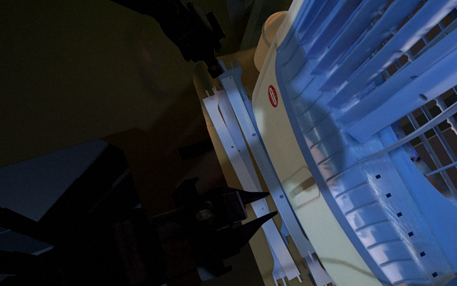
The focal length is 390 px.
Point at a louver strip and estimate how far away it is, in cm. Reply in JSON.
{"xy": [282, 208], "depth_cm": 87.7}
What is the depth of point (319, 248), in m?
0.803
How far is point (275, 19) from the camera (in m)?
0.934
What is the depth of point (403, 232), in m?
0.536
